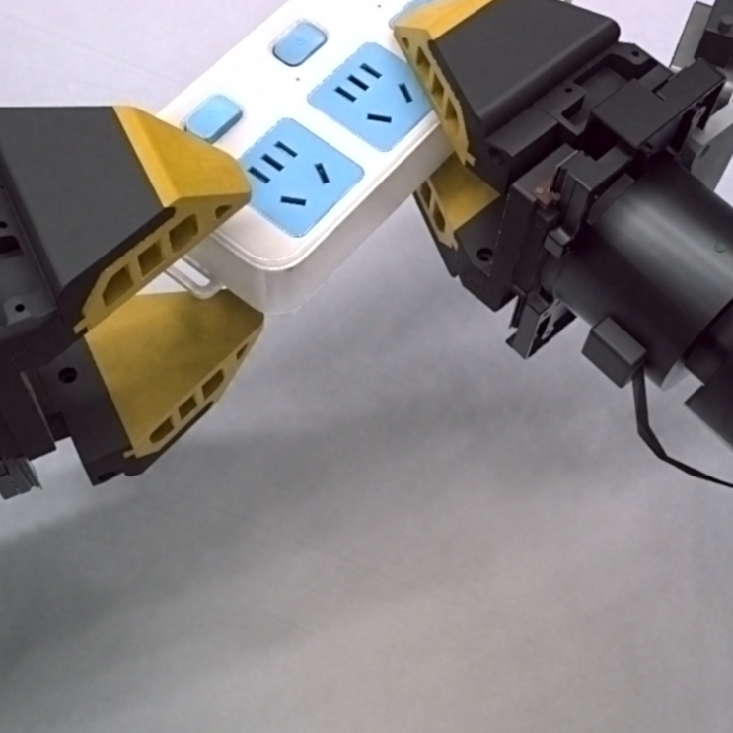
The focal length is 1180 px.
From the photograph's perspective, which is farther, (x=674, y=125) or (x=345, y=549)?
(x=345, y=549)

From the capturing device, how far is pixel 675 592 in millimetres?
480

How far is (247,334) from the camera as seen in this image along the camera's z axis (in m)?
0.393

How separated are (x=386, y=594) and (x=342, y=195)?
17.8 cm

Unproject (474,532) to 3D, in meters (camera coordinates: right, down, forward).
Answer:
(0.044, 0.068, 0.481)

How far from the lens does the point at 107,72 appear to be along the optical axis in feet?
1.799

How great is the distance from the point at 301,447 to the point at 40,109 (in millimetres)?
212

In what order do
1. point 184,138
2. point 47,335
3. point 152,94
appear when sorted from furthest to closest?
point 152,94, point 184,138, point 47,335

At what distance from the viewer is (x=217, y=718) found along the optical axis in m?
0.443

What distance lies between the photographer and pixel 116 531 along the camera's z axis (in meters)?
0.466

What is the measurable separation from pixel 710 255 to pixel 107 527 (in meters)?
0.257

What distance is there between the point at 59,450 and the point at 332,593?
0.407 feet

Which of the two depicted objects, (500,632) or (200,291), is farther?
(500,632)

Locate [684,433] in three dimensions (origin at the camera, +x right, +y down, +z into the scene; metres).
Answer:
(0.138, 0.029, 0.509)

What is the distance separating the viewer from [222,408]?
1.609 feet

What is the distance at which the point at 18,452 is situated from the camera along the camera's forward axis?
0.340m

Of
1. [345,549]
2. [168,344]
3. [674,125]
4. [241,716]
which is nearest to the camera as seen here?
[674,125]

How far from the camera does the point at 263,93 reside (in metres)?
0.379

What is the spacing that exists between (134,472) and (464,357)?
0.564 feet

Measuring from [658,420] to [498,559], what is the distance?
0.097 meters

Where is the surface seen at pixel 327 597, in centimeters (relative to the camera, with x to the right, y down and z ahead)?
(-1.6, 9.1, 46.5)

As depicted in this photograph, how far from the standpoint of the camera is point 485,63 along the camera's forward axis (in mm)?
352
